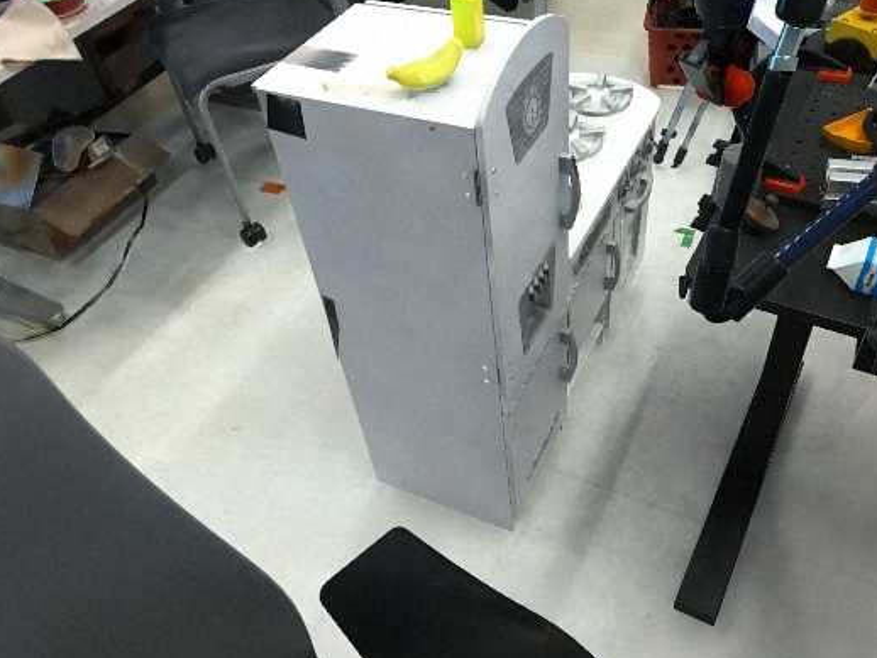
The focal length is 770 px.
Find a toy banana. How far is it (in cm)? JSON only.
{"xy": [413, 71], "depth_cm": 84.8}
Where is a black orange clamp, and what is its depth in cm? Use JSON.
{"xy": [772, 173], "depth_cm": 85.1}
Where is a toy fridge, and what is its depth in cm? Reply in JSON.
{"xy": [512, 146], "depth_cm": 88.6}
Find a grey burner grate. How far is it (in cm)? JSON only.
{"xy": [586, 104], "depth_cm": 153.5}
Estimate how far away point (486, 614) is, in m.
0.51
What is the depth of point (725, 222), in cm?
52.8
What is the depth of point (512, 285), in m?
1.01
